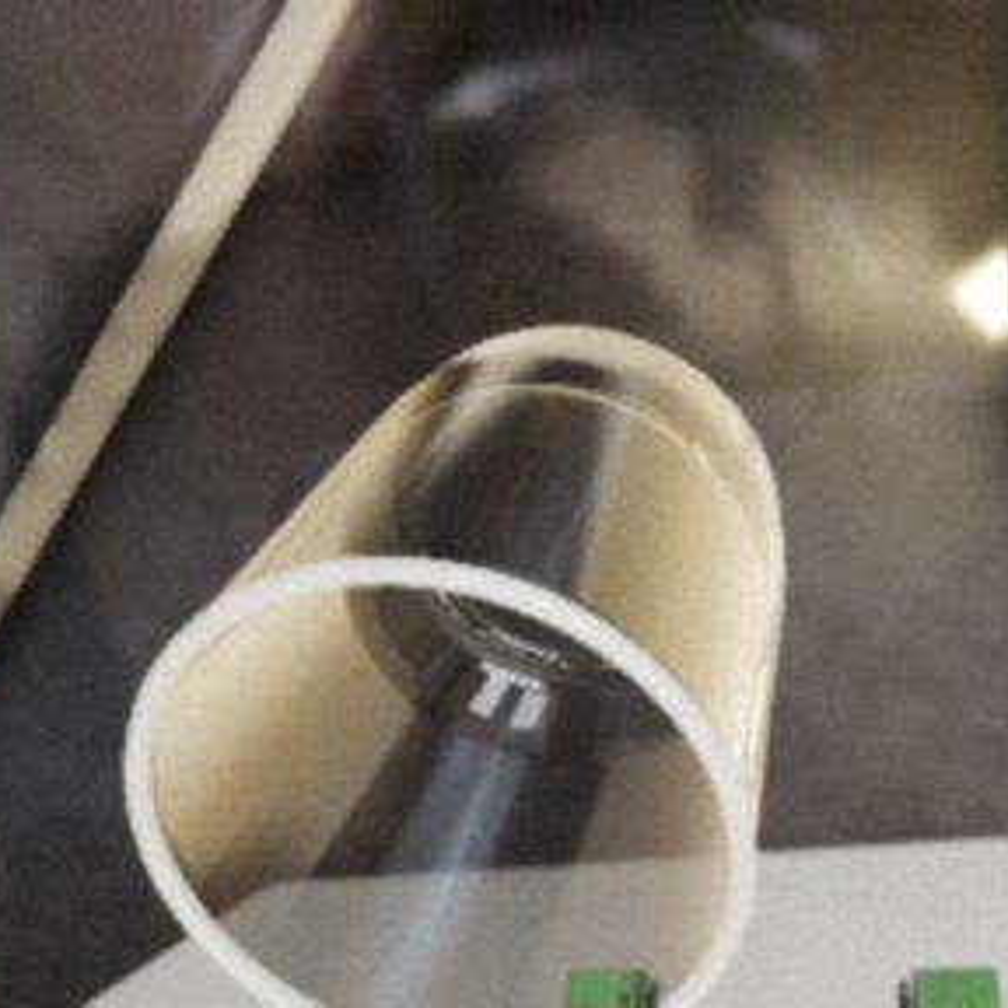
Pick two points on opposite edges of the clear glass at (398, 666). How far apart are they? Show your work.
Actual span ≈ 7.4 cm
Opposite edges: (150, 666), (777, 666)
Apparent span = 777 - 150 = 627 px
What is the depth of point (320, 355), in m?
0.26
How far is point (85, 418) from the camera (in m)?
0.26
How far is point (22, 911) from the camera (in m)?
0.33
